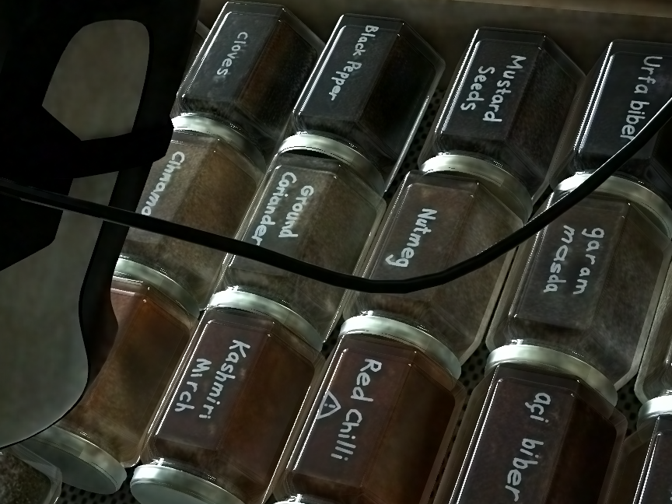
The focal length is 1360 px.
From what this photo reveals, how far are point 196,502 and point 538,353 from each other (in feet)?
0.58

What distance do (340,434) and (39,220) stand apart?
0.820ft

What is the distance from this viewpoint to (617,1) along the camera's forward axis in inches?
28.22

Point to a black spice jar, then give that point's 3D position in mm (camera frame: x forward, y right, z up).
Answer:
(384, 103), at (753, 27, 82)

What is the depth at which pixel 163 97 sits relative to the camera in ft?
1.33

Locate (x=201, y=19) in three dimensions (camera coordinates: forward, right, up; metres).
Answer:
(0.857, -0.085, 0.147)

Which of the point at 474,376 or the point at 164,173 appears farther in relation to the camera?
the point at 164,173

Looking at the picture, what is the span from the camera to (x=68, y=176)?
15.85 inches

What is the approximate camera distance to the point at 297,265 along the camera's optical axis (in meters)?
0.39

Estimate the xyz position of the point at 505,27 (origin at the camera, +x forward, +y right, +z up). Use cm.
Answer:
(75.5, 9.4, 12.5)

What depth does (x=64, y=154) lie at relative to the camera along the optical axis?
39.6 centimetres

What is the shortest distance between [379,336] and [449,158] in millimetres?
109

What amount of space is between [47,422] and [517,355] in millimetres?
231

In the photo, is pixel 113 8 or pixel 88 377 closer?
pixel 113 8

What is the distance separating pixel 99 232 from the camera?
0.44 m

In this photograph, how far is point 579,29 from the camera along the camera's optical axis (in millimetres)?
733

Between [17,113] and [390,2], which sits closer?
[17,113]

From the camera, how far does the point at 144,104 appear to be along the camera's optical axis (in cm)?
40.2
